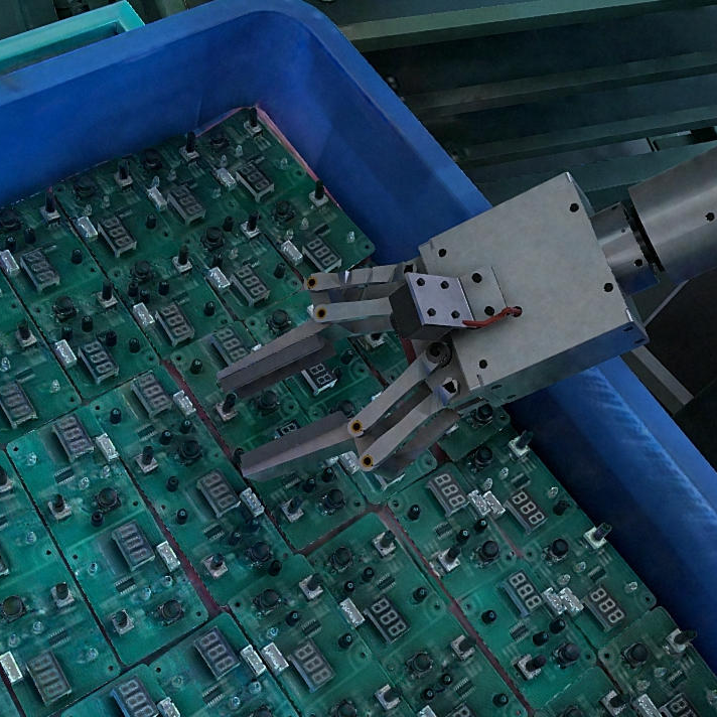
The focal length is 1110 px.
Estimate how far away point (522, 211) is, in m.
0.53
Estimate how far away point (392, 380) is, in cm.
68.6
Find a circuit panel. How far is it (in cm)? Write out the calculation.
Location: (321, 654)
Edges: (281, 685), (358, 633)
Apparent span = sqrt((358 - 281)^2 + (685 - 633)^2) = 93 px
Real span ≈ 5.1 cm
Distance from the camera = focal length * real span / apparent span = 1110 * 5.1 / 93 = 60.9 cm
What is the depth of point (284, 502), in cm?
63.4
